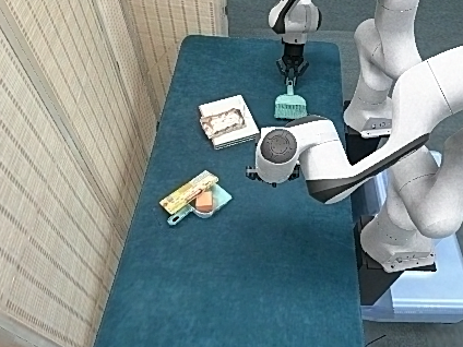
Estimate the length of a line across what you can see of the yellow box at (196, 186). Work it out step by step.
Physical span ~ 18.4 cm
Edge pixels: (165, 208), (214, 174)
Span in the image = sqrt((214 - 165)**2 + (208 - 174)**2) = 60 px
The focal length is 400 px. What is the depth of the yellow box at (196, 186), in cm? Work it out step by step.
Depth = focal length * physical span / span in the image = 400 * 18.4 / 60 = 122.7 cm
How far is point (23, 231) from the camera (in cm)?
79.3
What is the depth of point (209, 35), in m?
1.850
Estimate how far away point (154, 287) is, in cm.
112.7
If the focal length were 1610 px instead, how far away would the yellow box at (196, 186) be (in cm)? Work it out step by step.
Depth = focal length * physical span / span in the image = 1610 * 18.4 / 60 = 493.7 cm
